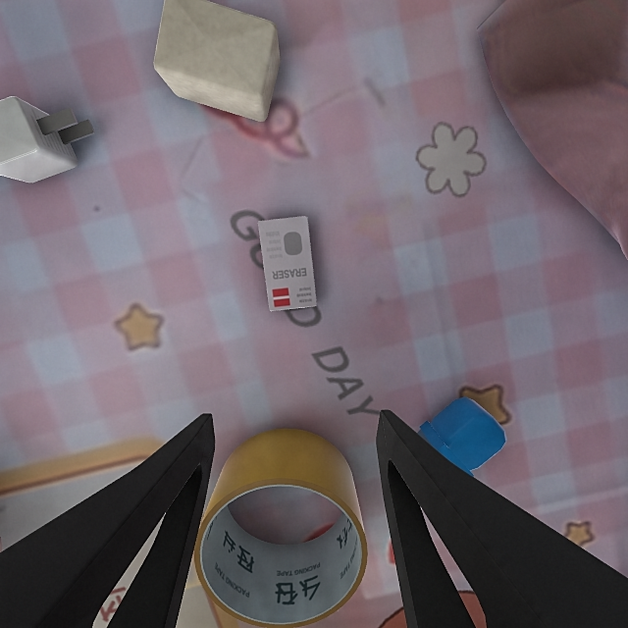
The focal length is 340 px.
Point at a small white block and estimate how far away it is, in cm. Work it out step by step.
Pixel: (287, 281)
Edge pixels: (282, 218), (292, 309)
Apparent span = sqrt((292 - 282)**2 + (309 - 218)**2) = 92 px
Physical span ~ 4.6 cm
Depth = focal length * physical span / apparent span = 340 * 4.6 / 92 = 17.0 cm
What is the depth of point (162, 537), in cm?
8.7
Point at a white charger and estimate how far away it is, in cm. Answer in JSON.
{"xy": [35, 145], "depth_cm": 14.8}
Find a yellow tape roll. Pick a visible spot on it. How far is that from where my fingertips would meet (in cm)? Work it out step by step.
Where the fingertips would meet: pixel (296, 427), depth ~ 11.0 cm
Yellow tape roll: pixel (261, 590), depth ~ 18.3 cm
Ahead = object depth - fingertip depth = 18.3 - 11.0 = 7.3 cm
Right of the fingertips ~ -2.2 cm
Down from the fingertips ~ 11.1 cm
Distance = sqrt(ahead**2 + right**2 + down**2) = sqrt(7.3**2 + (-2.2)**2 + 11.1**2) = 13.5 cm
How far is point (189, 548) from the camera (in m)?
0.09
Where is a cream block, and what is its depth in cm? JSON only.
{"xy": [201, 44], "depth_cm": 14.2}
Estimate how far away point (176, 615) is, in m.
0.08
